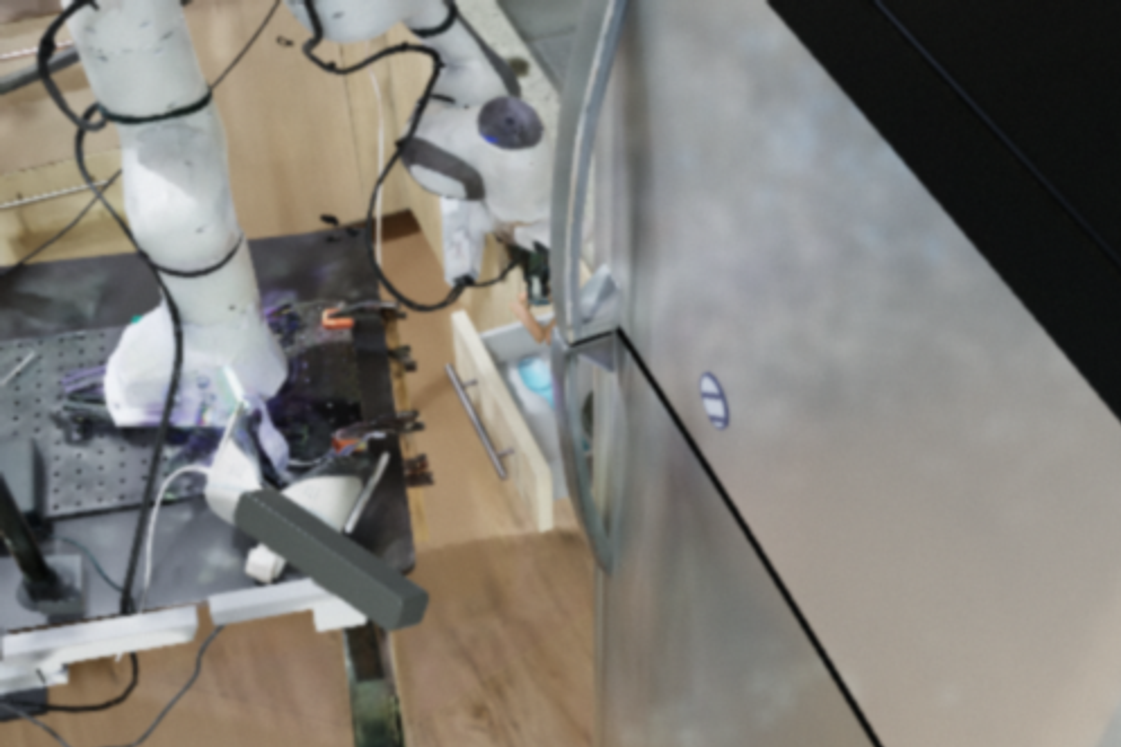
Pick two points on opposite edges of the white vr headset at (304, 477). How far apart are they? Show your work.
True span ≈ 18.7 cm
Opposite edges: (217, 451), (368, 496)
Span in pixels = √((368 − 217)² + (496 − 451)²) = 158 px
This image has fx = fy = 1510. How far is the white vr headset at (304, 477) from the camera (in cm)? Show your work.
Distance = focal length × true span / span in pixels = 1510 × 18.7 / 158 = 178.7 cm
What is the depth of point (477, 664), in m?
2.577
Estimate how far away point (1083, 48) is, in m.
0.967
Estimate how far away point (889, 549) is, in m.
1.062
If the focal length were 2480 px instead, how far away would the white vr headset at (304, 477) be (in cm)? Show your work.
Distance = focal length × true span / span in pixels = 2480 × 18.7 / 158 = 293.5 cm
